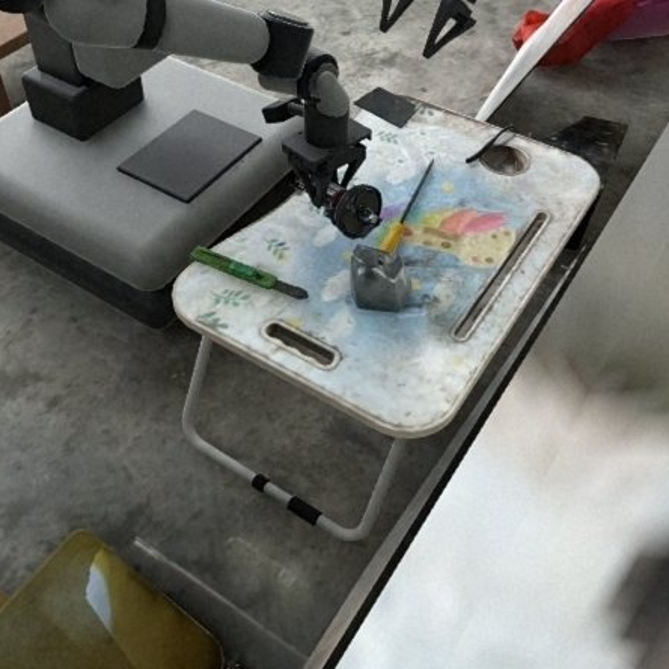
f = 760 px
Q: What's the depth of the spot at pixel x=279, y=270 in this frame?
A: About 100.1 cm
Q: Find the distance between the grey faceted block located at x=374, y=274 and the camera.
A: About 92.8 cm
Q: What's the camera depth reading for the spot at pixel x=389, y=122?
A: About 122.2 cm
Q: Could you work out the distance between the green utility knife located at x=204, y=253 and the grey faceted block located at x=374, y=274?
A: About 24.1 cm
Q: Give an estimate of the distance between the spot at pixel x=573, y=110 and the spot at pixel x=36, y=36.
A: About 113.1 cm
Q: Measure the straight-line distance from the spot at pixel x=389, y=122 to the spot at pixel x=333, y=635.
A: About 77.0 cm
Q: Tell me the distance between the spot at pixel x=62, y=85 and the spot at pixel x=279, y=270.
A: About 52.1 cm
